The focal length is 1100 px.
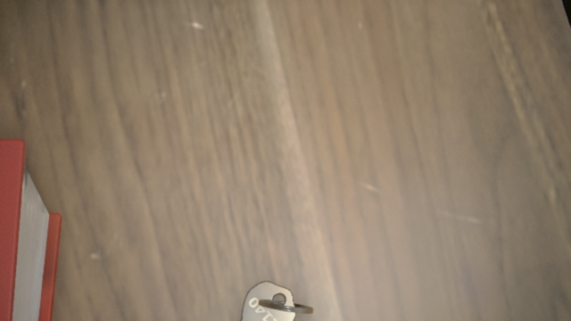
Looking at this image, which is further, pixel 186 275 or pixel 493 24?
pixel 493 24

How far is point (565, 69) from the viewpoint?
40.6 cm

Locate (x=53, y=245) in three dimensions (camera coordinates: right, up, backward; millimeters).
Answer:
(-81, -30, -381)

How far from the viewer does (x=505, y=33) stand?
0.410 metres

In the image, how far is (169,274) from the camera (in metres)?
0.382

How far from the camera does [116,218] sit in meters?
0.387

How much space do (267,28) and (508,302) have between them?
13.2 cm

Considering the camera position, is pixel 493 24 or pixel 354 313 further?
pixel 493 24

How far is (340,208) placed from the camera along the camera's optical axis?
15.35 inches

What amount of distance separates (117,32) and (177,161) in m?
0.055

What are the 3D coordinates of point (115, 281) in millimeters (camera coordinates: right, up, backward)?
(-59, -42, -381)

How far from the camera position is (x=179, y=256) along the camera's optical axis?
38.4 cm

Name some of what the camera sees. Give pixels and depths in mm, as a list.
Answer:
- key (265,292): 378 mm

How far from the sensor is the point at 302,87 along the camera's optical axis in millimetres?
402

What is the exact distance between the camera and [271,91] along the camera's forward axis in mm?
402

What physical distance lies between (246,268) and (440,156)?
8.1cm

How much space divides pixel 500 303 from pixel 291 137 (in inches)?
3.70
